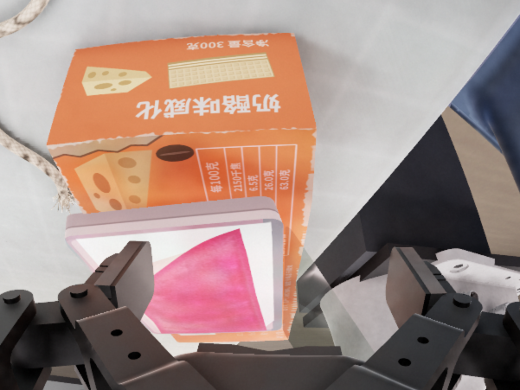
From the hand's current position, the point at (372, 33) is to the right.
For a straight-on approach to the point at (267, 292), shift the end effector 0.1 cm to the left and 2.9 cm down.
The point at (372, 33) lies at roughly 14.7 cm from the camera.
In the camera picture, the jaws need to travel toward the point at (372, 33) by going up.
